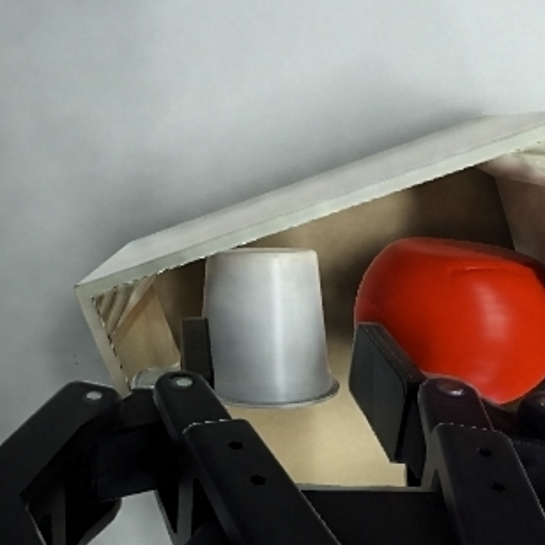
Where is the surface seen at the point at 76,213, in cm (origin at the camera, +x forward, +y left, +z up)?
(21.0, 7.4, 2.3)

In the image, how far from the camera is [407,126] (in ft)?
0.667

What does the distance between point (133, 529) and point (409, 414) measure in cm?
15.9

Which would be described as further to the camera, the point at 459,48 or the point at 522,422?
the point at 459,48

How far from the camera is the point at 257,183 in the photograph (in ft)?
0.681

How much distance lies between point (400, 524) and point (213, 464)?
0.030 m

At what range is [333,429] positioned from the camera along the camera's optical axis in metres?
0.225

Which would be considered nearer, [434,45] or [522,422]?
[522,422]

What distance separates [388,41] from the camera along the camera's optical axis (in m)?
0.197

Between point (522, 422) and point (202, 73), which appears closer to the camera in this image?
point (522, 422)

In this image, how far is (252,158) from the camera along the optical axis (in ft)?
0.674

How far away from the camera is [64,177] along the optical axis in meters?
0.206

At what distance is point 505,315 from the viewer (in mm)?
163

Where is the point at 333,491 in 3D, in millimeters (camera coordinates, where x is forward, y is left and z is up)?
(98, -9, -36)

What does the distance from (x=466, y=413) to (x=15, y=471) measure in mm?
85

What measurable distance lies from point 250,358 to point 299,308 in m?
0.021

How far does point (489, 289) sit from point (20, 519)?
0.129 meters

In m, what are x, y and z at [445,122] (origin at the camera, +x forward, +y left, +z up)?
(0.203, -0.057, 0.051)

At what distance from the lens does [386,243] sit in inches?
8.17

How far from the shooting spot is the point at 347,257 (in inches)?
8.21

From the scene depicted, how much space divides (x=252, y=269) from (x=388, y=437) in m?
0.059
